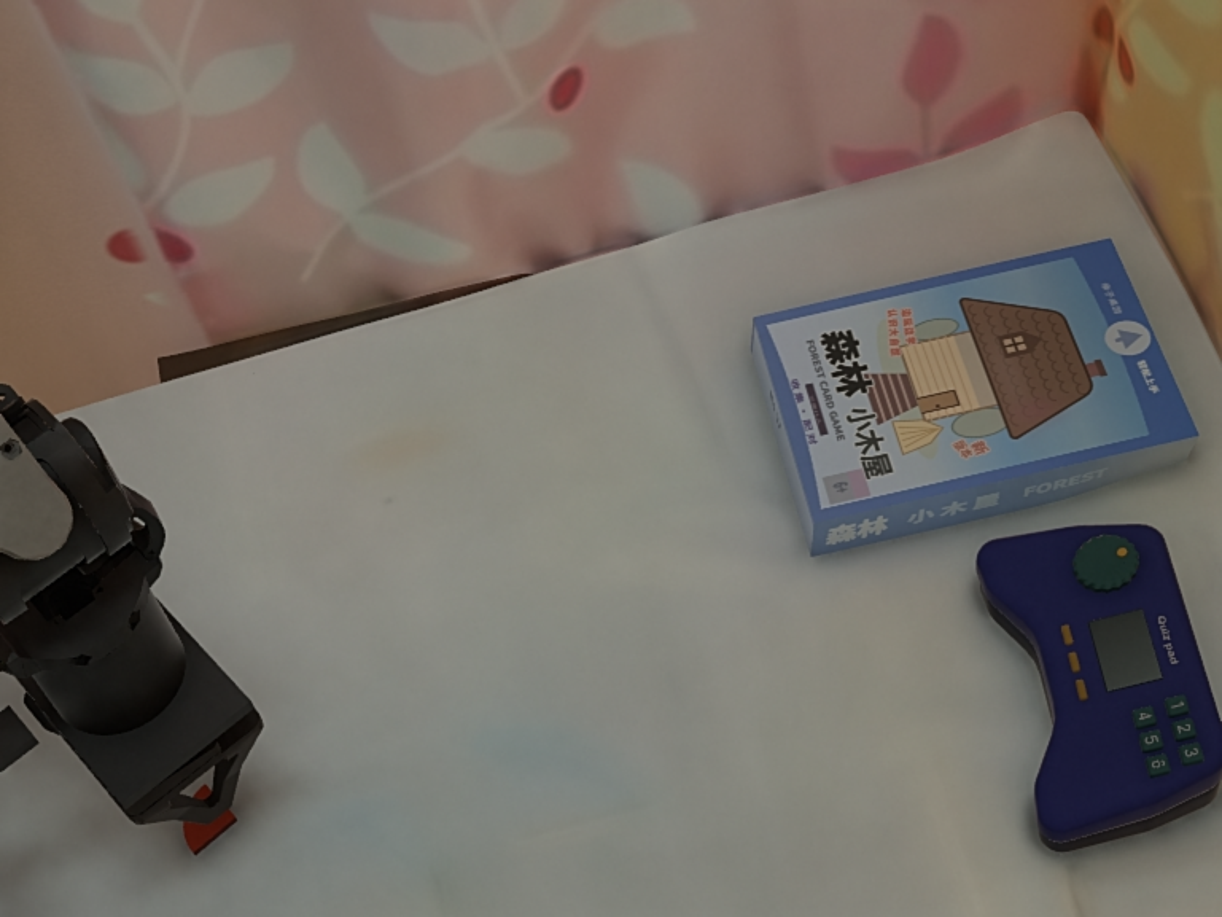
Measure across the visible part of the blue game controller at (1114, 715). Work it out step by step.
Real size ≈ 14.2 cm
Edges: (1070, 527), (1142, 832)
Size in pixels = sqrt((1142 - 1070)^2 + (832 - 527)^2) = 313 px
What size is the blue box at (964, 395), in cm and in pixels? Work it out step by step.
Real size ≈ 19.1 cm
Edges: (776, 438), (1161, 351)
Size in pixels = sqrt((1161 - 776)^2 + (438 - 351)^2) = 395 px
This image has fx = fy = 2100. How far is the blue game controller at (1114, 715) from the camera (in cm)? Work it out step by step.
Distance = focal length * real size / size in pixels = 2100 * 14.2 / 313 = 95.3 cm
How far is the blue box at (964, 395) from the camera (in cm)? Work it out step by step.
Distance = focal length * real size / size in pixels = 2100 * 19.1 / 395 = 101.5 cm
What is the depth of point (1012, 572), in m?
0.95
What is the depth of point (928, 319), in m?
1.05
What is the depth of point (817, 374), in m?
1.04
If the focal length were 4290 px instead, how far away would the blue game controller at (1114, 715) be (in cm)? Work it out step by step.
Distance = focal length * real size / size in pixels = 4290 * 14.2 / 313 = 194.6 cm
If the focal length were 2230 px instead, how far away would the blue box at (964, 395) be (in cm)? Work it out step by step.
Distance = focal length * real size / size in pixels = 2230 * 19.1 / 395 = 107.8 cm
